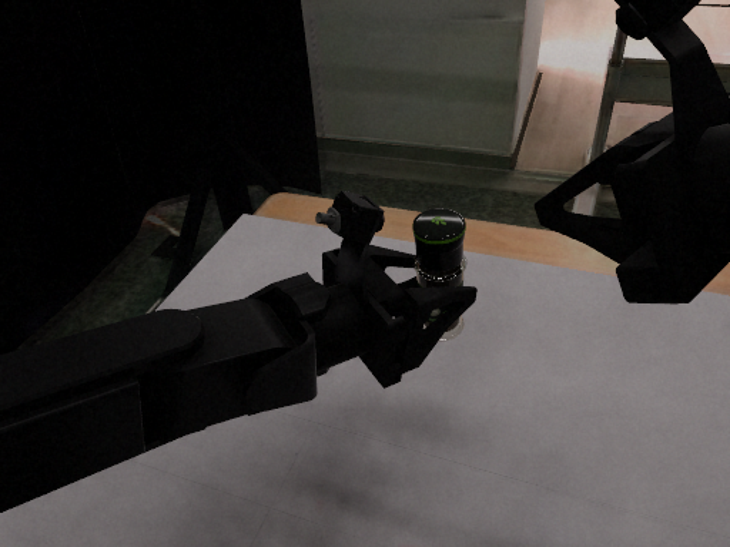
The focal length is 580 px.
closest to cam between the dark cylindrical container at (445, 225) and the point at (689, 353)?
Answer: Between the dark cylindrical container at (445, 225) and the point at (689, 353), the one closer to the camera is the dark cylindrical container at (445, 225).
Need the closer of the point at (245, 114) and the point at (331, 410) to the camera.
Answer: Looking at the point at (245, 114) and the point at (331, 410), the camera sits closer to the point at (331, 410).
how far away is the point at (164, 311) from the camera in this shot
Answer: The estimated depth of the point at (164, 311) from the camera is 0.375 m.
